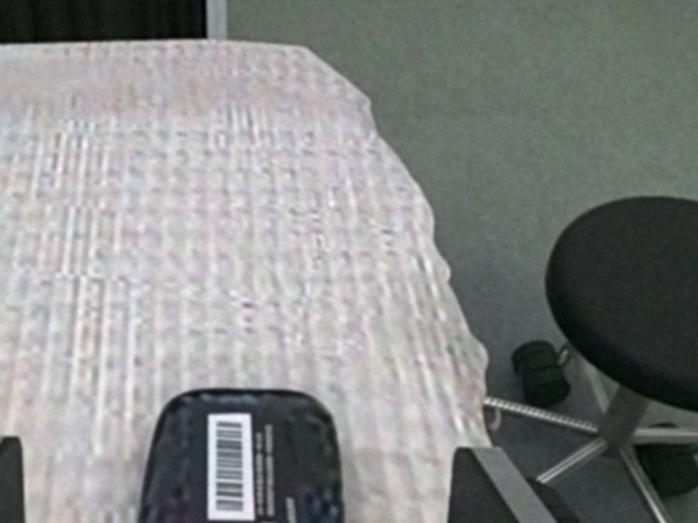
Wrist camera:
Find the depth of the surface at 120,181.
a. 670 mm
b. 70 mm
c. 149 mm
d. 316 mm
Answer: d. 316 mm
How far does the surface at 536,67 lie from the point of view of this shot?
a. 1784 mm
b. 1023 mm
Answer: a. 1784 mm
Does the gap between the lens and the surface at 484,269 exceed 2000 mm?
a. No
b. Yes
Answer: a. No
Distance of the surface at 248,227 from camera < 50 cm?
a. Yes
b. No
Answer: a. Yes
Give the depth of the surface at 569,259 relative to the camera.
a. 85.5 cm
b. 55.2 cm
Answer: a. 85.5 cm
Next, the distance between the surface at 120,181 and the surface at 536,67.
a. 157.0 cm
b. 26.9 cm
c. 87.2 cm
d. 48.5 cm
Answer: a. 157.0 cm
